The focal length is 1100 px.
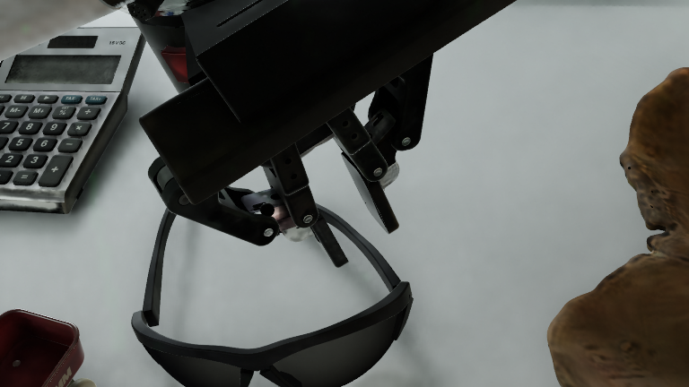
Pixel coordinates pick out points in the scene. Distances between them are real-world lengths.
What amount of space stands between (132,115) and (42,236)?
0.106m

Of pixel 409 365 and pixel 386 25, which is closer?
pixel 386 25

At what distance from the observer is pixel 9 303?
0.607m

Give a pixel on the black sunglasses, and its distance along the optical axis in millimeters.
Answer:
(377,326), 503 millimeters

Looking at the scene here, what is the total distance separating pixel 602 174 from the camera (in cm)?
58.1

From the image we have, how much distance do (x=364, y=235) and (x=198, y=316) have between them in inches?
3.81

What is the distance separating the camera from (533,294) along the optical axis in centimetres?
53.5

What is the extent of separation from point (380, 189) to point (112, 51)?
28.2 cm

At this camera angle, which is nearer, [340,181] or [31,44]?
[31,44]

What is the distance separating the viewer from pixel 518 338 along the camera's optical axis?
0.518 meters

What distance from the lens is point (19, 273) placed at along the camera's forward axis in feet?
2.042

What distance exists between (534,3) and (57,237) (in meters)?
0.326

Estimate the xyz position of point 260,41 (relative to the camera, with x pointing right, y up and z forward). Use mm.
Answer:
(-27, 48, 351)

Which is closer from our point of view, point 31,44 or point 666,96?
point 31,44

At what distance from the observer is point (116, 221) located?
0.636 metres

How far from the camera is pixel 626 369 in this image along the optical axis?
454mm

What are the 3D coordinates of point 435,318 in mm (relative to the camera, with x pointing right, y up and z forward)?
(44, -61, 537)

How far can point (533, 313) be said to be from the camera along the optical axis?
1.728 feet
